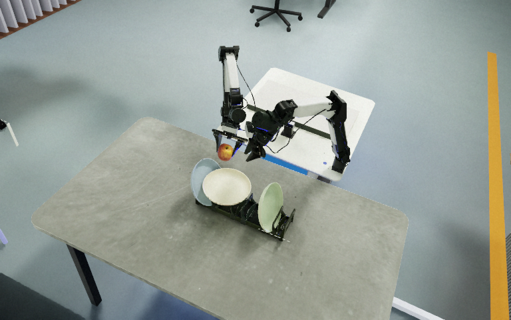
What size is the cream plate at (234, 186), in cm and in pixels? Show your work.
Actual span ≈ 19.8 cm
Edges: (202, 186), (250, 186)
Apparent span = 250 − 202 = 48 px
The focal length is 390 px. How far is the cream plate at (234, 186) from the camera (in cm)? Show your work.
Distance from the camera = focal length × actual span / apparent span = 390 × 19.8 / 48 = 160.9 cm
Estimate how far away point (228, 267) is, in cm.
145.4
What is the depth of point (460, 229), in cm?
265.7
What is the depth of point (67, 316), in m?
2.007
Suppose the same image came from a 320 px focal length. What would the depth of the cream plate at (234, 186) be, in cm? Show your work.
Distance from the camera = focal length × actual span / apparent span = 320 × 19.8 / 48 = 132.0 cm
